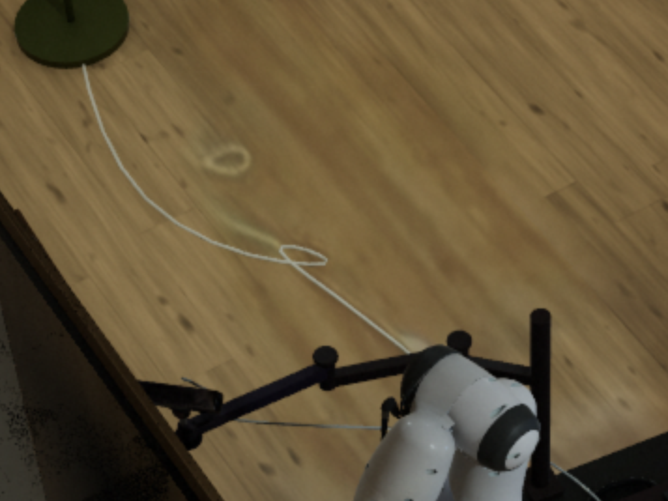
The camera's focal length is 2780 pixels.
Seen from the camera, the point at (72, 318) lies at a depth of 2.93 meters.
The distance separating the point at (85, 386) and the point at (174, 490) is roughly 0.22 meters.
From the viewpoint of this photo, the point at (174, 490) is 2.80 meters away.
Looking through the camera, the point at (85, 386) is about 2.96 meters away.
